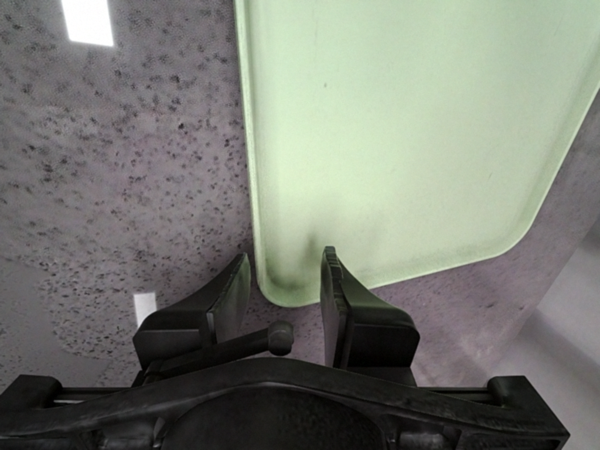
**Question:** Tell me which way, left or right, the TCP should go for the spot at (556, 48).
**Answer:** Going by the photo, right.

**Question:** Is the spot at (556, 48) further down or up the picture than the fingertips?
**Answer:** The spot at (556, 48) is further up in the picture.

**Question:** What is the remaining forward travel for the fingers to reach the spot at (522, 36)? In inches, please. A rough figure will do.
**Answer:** I'd say 4 in.

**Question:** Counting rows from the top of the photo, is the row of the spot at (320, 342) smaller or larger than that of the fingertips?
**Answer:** The row number is larger for the spot at (320, 342).

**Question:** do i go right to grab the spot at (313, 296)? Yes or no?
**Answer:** Yes.

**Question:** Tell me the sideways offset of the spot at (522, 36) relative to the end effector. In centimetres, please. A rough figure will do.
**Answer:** About 15 cm to the right, I think.

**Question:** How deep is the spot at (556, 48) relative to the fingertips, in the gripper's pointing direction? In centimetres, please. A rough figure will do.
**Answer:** 10 cm or so.

